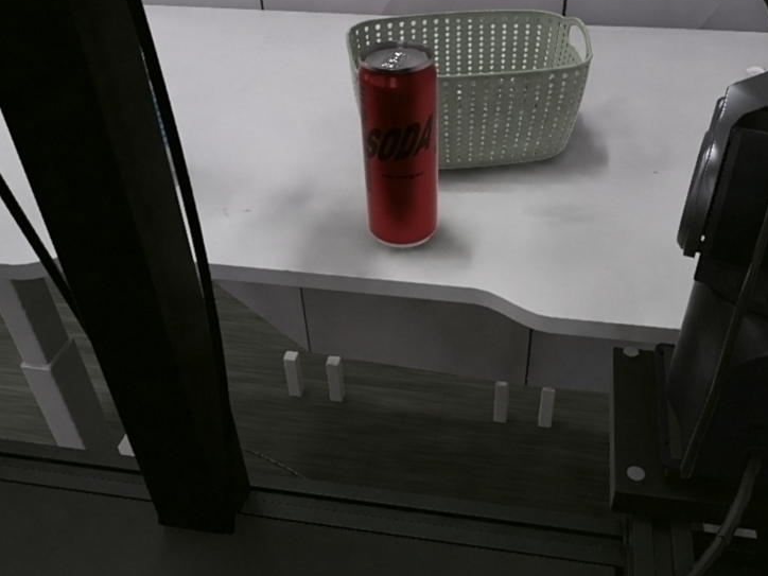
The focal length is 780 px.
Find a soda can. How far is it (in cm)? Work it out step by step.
Location: (407, 105)
Edge pixels: (397, 40), (397, 246)
Apparent size = 246 - 40 = 206 px
Actual size ≈ 15.1 cm
Depth = focal length · actual size / apparent size = 780 · 15.1 / 206 = 57.2 cm
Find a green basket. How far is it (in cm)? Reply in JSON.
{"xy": [487, 139], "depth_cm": 68.8}
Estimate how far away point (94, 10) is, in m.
0.262
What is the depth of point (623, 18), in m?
0.983
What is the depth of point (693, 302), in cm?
38.4
